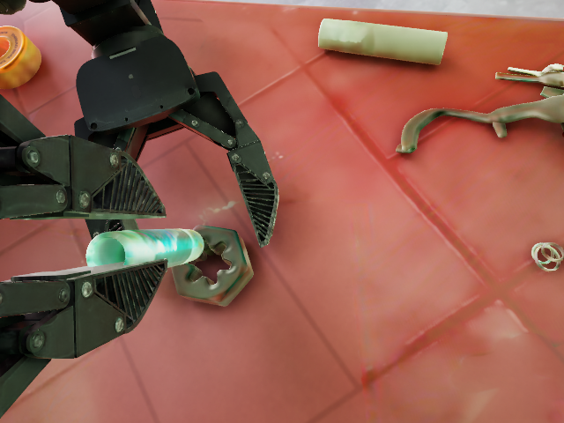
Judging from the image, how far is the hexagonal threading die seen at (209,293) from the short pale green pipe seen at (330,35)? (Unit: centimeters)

23.8cm

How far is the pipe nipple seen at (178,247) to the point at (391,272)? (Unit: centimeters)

15.8cm

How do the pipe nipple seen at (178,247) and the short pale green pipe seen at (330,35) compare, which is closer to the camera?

the pipe nipple

